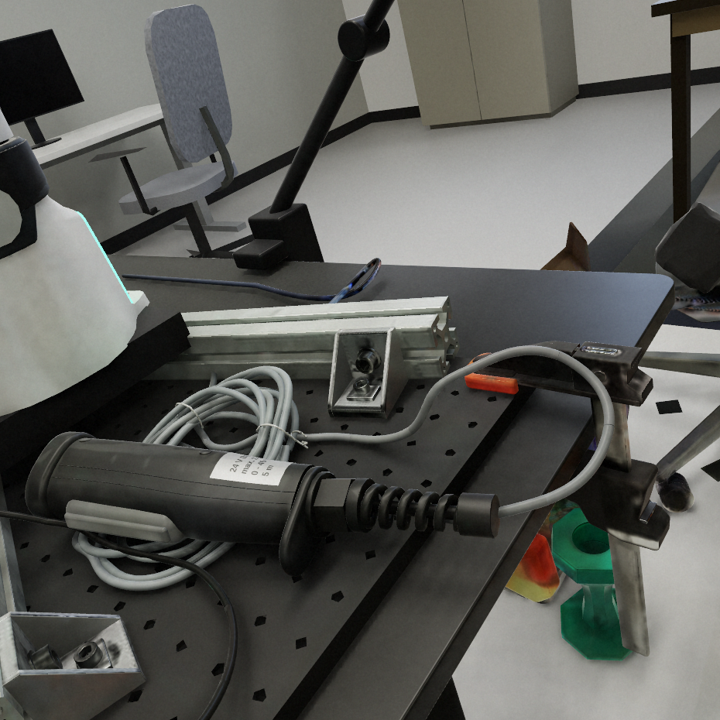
Operator: Give an estimate of the distance between the grey cable @ (527, 503) and the black cylinder @ (175, 502).
Robot: distance from the grey cable @ (527, 503) to the black cylinder @ (175, 502) is roughly 16.6 centimetres
Operator: Distance between the spot at pixel (651, 599) and the spot at pixel (693, 425) please
Robot: The spot at pixel (651, 599) and the spot at pixel (693, 425) sit about 48.9 centimetres from each other.
Operator: the depth at the grey cable @ (527, 503)?
Robot: The camera is separated from the grey cable @ (527, 503) by 27.3 centimetres.
Operator: The spot at pixel (218, 668) or the black cylinder @ (175, 502), farther from camera?
Robot: Of the spot at pixel (218, 668) and the black cylinder @ (175, 502), the camera is farther from the black cylinder @ (175, 502).
Operator: Measure the straight-line distance from the spot at pixel (353, 598) to the spot at pixel (245, 374).
Robot: Measured point to point, the spot at pixel (353, 598) and the spot at pixel (245, 374) are 18.4 centimetres apart.
Operator: How far is the spot at pixel (218, 668) to the spot at pixel (708, 538)?
Robot: From the spot at pixel (218, 668) to the spot at pixel (708, 538) it is 114.9 centimetres.
Operator: Estimate the camera's range to the spot at pixel (353, 598).
Robot: Relative to the camera, the spot at pixel (353, 598) sits at a depth of 27.9 centimetres.
